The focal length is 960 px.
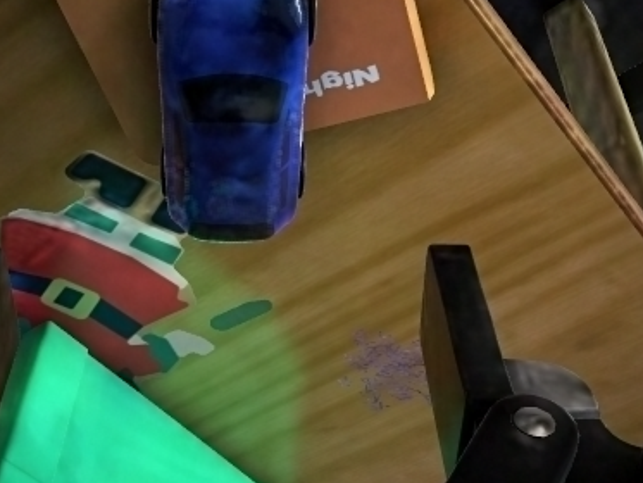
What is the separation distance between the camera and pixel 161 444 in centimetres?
31.4

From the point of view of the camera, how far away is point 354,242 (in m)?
0.273

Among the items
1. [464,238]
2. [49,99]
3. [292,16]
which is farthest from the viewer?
[464,238]

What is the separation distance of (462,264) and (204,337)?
6.13 inches

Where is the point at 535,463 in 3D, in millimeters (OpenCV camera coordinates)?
(26, 27, 120)

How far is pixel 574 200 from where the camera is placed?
0.868 ft

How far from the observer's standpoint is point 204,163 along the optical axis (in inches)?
7.80

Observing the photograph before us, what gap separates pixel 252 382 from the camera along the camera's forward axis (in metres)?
0.315

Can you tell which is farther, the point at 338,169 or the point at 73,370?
the point at 73,370

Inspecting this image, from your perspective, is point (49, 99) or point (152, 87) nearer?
point (152, 87)

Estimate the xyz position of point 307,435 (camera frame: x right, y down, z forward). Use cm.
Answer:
(-0.5, 6.7, 33.6)

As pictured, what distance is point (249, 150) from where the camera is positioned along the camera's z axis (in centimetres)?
19.7

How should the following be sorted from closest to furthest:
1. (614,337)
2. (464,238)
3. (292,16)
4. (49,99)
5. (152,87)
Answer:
1. (292,16)
2. (152,87)
3. (49,99)
4. (464,238)
5. (614,337)

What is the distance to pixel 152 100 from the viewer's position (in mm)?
216

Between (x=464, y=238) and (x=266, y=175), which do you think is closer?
(x=266, y=175)

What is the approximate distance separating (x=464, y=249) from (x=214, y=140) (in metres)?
0.061

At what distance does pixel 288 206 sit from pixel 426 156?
5.1 centimetres

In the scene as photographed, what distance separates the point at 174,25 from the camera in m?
0.183

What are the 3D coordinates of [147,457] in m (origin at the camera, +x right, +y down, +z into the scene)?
(-0.055, 0.069, 0.305)

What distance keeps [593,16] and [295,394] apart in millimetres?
622

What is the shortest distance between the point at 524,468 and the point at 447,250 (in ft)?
0.160

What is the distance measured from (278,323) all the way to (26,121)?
0.100 m

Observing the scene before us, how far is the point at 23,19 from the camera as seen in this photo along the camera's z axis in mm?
220
